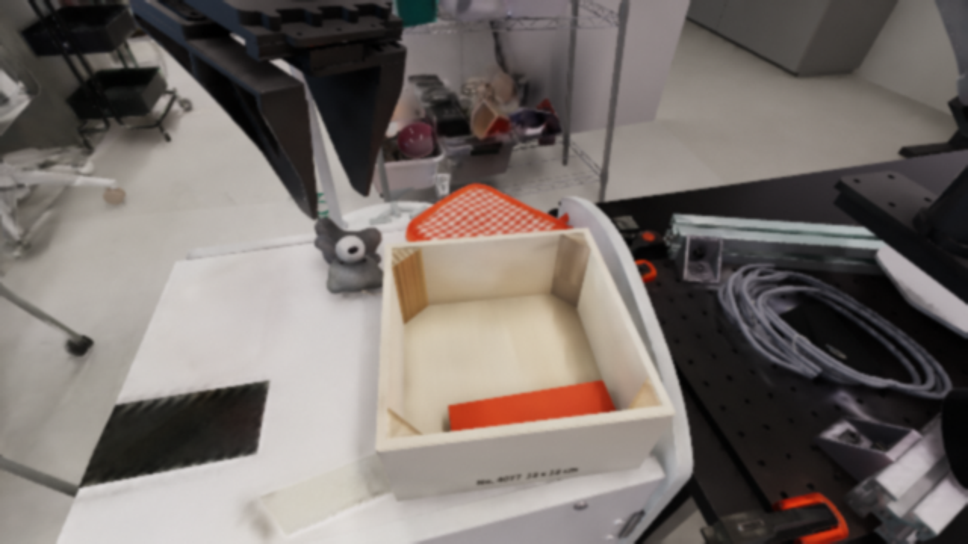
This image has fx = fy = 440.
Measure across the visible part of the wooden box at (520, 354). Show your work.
Actual span ≈ 13.1 cm
Opposite edges: (379, 374), (641, 338)
Span in the image = √((641 - 379)² + (374 - 338)²) = 264 px
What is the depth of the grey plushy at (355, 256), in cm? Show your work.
Actual span ≈ 4.2 cm
Opposite edges: (323, 256), (380, 256)
Span in the image = 380 - 323 = 57 px
Distance from the camera = focal length · actual span / span in the image = 440 · 4.2 / 57 = 32.4 cm
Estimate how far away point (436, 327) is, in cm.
29.9
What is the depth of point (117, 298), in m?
1.42
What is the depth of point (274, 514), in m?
0.22
